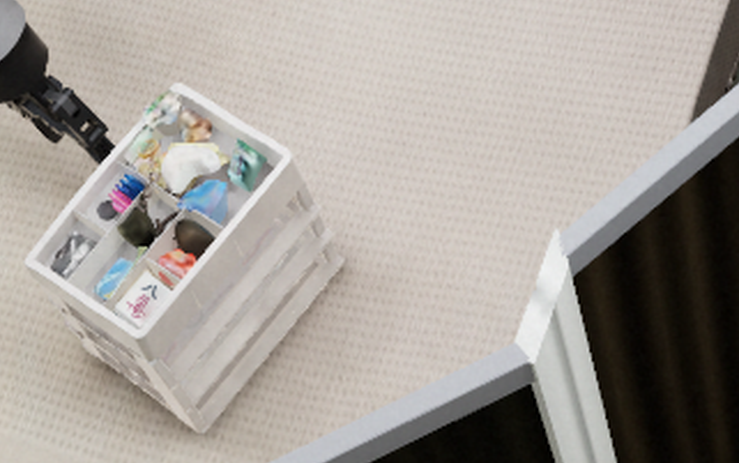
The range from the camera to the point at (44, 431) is 8.2 feet.
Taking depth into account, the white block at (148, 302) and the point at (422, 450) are 2.9 feet apart.
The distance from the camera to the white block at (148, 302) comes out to 7.5 feet.
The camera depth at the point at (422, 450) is 4.6 feet.
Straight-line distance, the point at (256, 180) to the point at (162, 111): 0.3 feet.
